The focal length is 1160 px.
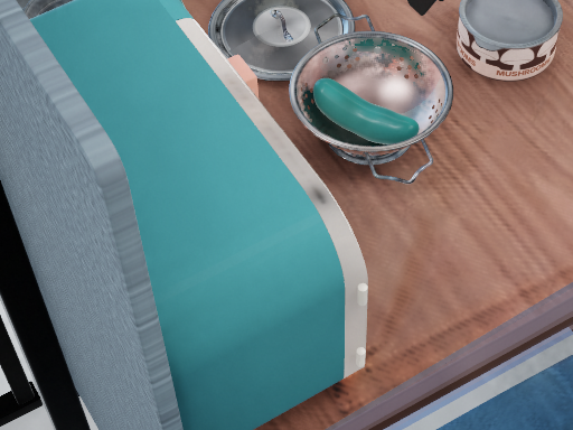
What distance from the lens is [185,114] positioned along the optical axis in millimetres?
553

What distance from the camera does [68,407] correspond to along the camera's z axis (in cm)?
77.7

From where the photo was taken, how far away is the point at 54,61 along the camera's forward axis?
0.36m

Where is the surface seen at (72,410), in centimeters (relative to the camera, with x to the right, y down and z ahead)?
(-14.4, 13.1, 78.2)

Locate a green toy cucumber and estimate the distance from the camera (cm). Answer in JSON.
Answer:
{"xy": [378, 128], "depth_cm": 70.5}

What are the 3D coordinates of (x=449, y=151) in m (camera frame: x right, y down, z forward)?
(0.102, -0.040, 0.730)

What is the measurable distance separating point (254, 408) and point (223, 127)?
13.8 cm

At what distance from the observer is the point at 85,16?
0.59 meters

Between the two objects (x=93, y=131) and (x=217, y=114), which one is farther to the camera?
(x=217, y=114)

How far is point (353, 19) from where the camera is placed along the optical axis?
754 millimetres

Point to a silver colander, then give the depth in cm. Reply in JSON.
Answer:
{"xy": [391, 92], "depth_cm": 74.5}

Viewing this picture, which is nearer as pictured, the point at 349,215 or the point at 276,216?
the point at 276,216

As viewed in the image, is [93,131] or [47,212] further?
[47,212]

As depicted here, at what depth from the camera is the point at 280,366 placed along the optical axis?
0.55 m

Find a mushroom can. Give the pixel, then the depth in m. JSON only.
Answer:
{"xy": [538, 58], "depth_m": 0.752}

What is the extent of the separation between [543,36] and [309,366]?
305 mm

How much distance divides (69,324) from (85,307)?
0.10 metres

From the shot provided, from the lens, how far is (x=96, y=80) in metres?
0.57

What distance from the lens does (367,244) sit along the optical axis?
0.69 meters

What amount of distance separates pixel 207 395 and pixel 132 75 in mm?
160
